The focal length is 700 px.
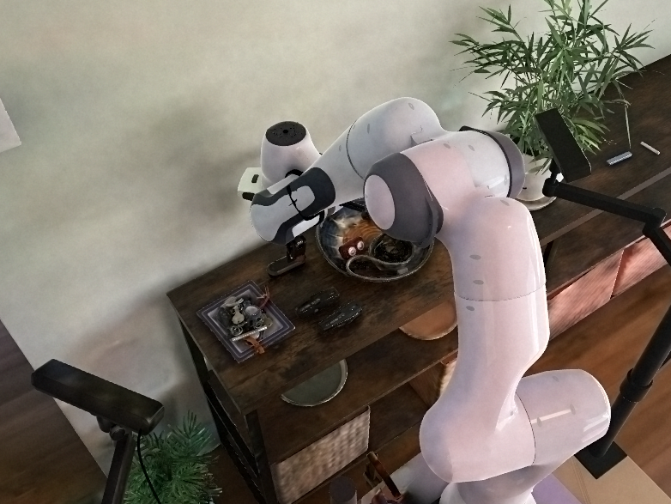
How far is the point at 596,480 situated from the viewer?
4.018ft

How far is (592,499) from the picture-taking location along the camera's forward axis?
1202 mm

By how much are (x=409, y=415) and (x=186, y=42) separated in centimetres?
130.9

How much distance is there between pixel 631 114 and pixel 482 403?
140.9 cm

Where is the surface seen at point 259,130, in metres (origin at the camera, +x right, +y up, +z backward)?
(-0.152, 0.243, -1.422)

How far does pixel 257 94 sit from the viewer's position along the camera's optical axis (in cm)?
135.9

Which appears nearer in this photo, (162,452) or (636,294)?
(162,452)

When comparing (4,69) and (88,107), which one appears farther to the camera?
(88,107)

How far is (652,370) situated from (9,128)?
3.453 ft

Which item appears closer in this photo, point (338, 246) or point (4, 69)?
point (4, 69)

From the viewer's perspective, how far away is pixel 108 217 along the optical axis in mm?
1350

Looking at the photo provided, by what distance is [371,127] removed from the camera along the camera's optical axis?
93.2cm

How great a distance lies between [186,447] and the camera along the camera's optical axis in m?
1.709

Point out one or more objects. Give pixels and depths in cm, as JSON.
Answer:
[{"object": "green plant", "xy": [535, 178], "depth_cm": 162.6}]

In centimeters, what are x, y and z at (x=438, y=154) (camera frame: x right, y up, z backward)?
(12.3, 11.7, -84.3)

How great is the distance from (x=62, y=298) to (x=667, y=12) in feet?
5.774

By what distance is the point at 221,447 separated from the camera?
2.120m

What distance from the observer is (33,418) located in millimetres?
2199
